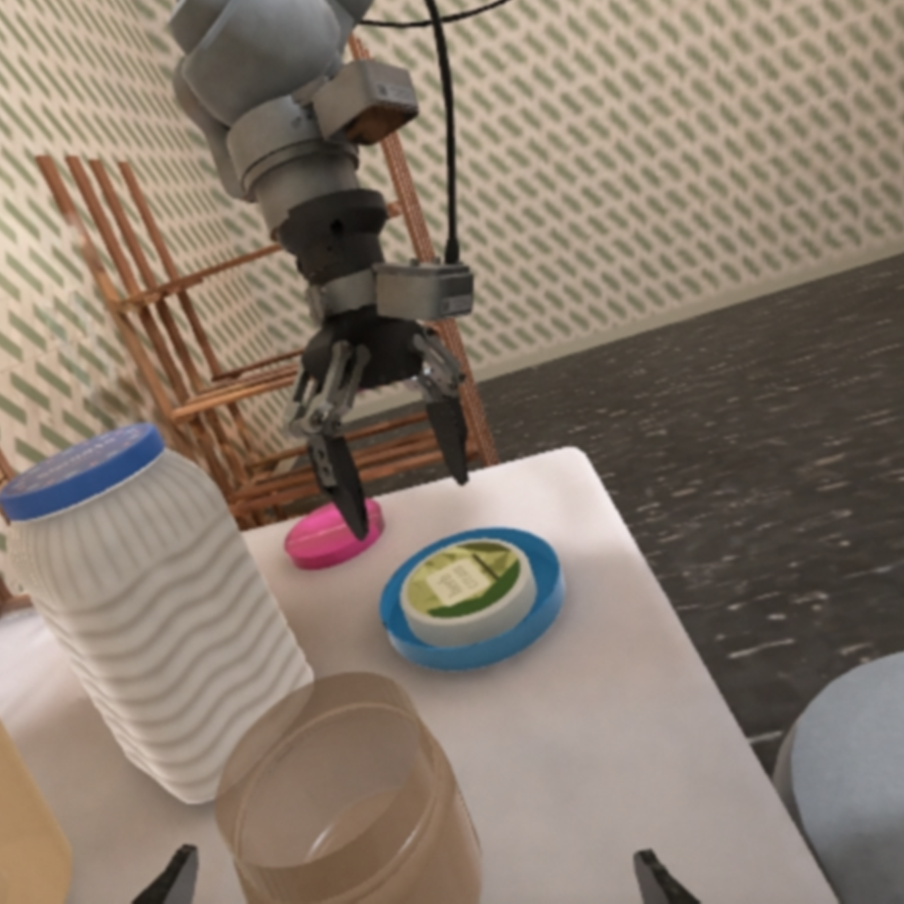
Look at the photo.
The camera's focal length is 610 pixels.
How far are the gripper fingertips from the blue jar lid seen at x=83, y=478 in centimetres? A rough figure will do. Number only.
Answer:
23
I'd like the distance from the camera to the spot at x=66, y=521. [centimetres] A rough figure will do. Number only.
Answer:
31
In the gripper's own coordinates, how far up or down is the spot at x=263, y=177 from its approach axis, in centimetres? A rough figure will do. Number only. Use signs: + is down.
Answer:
-24
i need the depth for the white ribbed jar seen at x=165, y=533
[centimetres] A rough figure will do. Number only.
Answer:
33
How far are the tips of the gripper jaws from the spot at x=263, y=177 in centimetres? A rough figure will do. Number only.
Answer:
32
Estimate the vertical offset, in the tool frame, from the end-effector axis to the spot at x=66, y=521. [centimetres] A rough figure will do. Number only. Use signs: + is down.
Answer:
-5
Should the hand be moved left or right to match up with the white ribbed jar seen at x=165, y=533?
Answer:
left
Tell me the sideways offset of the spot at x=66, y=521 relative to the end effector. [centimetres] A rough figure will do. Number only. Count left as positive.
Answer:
+17
